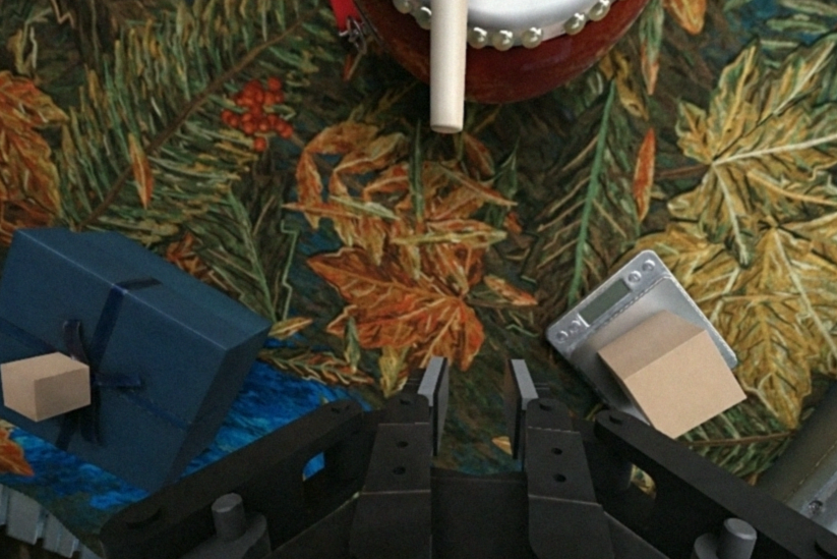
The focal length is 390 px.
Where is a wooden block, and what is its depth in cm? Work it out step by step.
Location: (689, 361)
Endpoints: (640, 323), (703, 422)
Apparent size = sqrt((703 - 640)^2 + (422 - 323)^2) = 117 px
Physical size ≈ 8.2 cm
Depth = focal length * physical size / apparent size = 390 * 8.2 / 117 = 27.3 cm
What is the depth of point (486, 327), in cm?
33.6
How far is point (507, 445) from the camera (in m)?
0.37
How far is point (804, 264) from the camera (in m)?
0.31
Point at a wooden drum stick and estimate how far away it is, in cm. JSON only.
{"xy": [453, 8], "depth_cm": 16.2}
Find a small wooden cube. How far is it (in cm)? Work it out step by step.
Location: (61, 379)
Endpoints: (40, 355), (52, 416)
Apparent size = sqrt((52 - 40)^2 + (416 - 355)^2) = 62 px
Physical size ≈ 4.3 cm
Depth = focal length * physical size / apparent size = 390 * 4.3 / 62 = 27.0 cm
